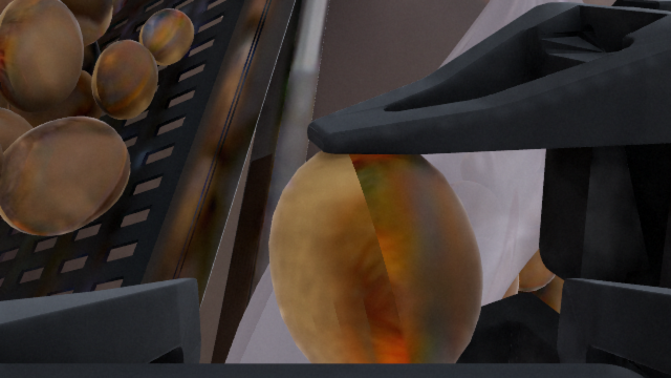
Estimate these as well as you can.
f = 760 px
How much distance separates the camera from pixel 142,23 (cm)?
Pixel 142,23 is at a depth of 49.2cm.
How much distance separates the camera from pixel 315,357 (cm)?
Pixel 315,357 is at a depth of 14.6cm.
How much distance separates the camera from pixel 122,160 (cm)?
Pixel 122,160 is at a depth of 34.9cm.
